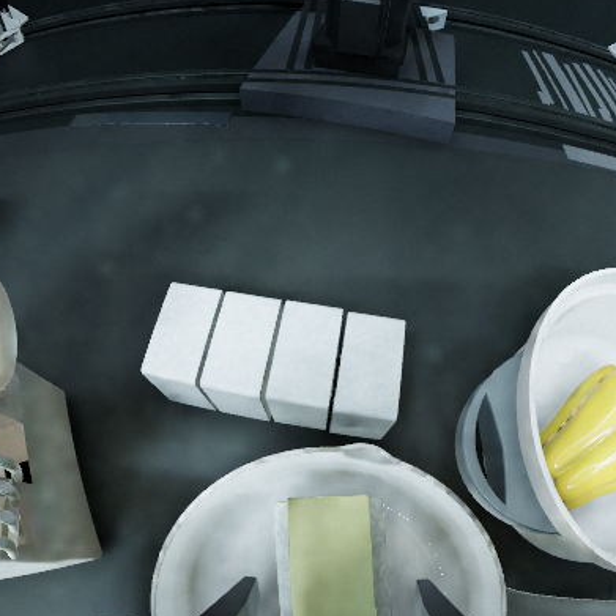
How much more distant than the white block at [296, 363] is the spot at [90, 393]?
3.3 cm

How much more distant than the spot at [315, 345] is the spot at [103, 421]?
2.4 cm

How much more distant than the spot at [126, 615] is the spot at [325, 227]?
8.6 cm

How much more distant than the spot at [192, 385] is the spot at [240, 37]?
18.4 cm

